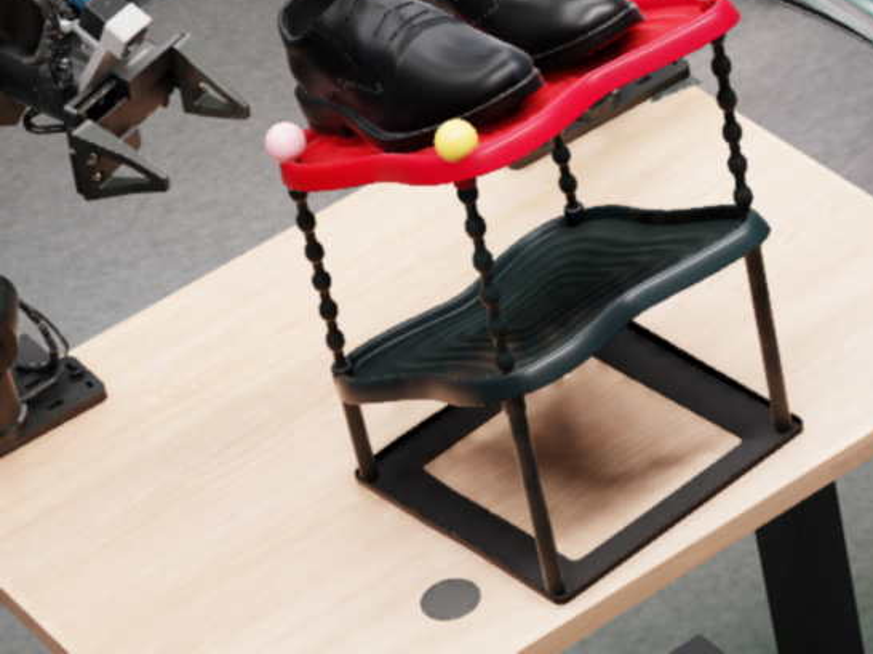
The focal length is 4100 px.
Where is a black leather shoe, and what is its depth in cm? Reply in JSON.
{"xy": [400, 72], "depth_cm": 299.6}
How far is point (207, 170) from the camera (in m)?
4.94
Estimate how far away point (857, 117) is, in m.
4.79
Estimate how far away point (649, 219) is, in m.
3.26
